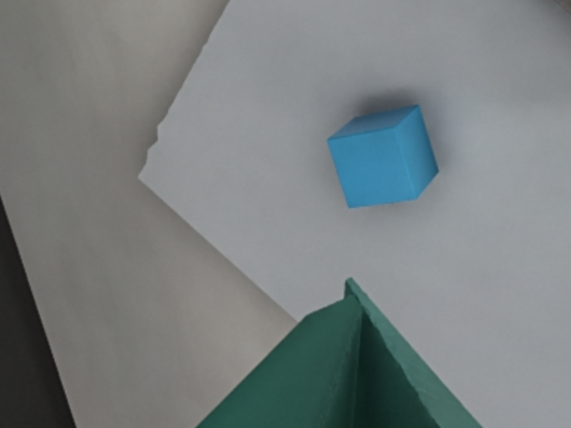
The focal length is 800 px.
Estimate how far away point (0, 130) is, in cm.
31.6
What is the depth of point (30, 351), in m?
0.332
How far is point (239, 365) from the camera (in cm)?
28.9
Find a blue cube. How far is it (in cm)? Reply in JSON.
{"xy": [371, 161], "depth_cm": 20.6}
